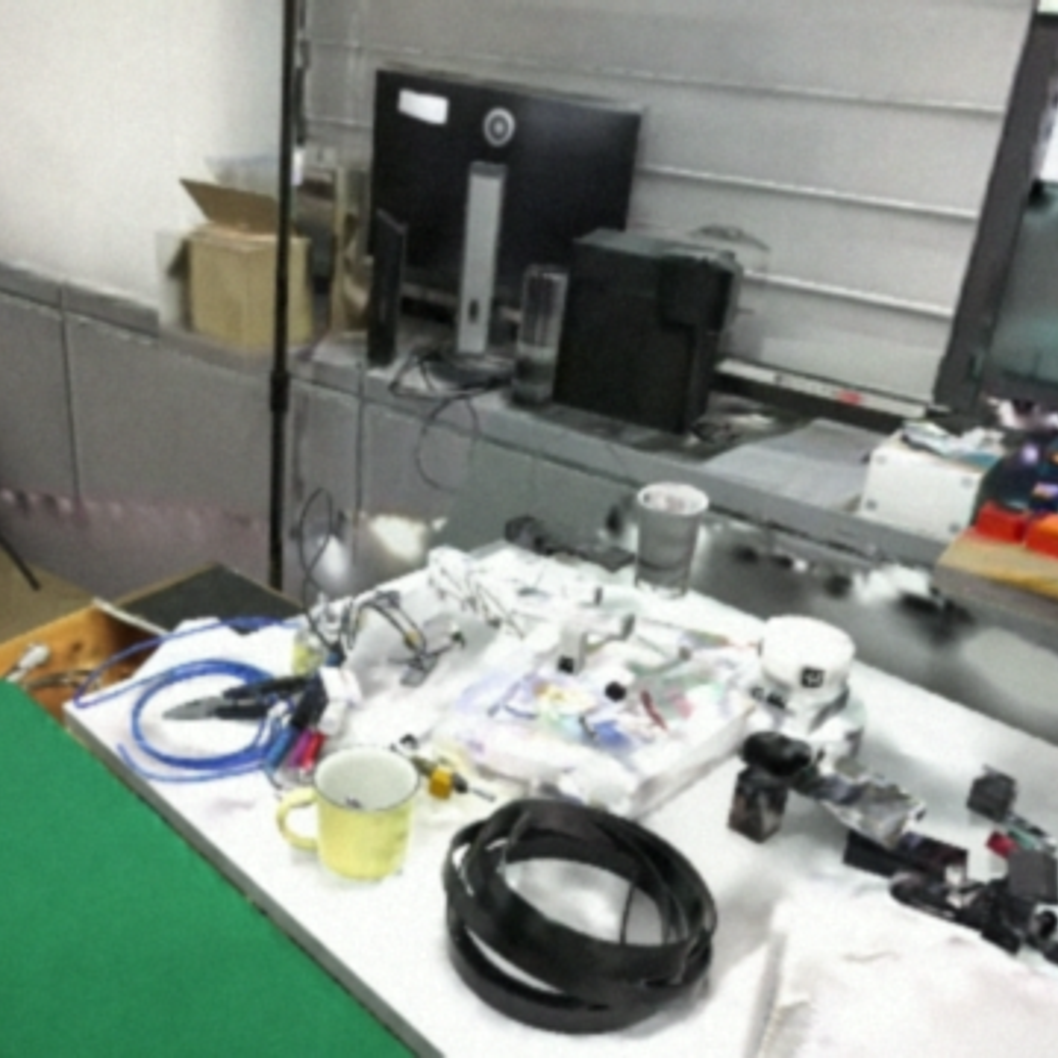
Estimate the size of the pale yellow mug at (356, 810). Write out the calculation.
Actual span ≈ 11.7 cm
Edges: (323, 861), (396, 751)
Span in pixels = √((396 - 323)² + (861 - 751)²) = 132 px
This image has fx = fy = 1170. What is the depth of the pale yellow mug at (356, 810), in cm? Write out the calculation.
Depth = focal length · actual span / span in pixels = 1170 · 11.7 / 132 = 103.7 cm
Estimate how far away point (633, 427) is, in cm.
197.7
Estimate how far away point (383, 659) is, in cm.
138.6
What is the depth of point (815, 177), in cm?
193.1
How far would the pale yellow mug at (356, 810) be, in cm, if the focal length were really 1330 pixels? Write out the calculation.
Depth = focal length · actual span / span in pixels = 1330 · 11.7 / 132 = 117.9 cm
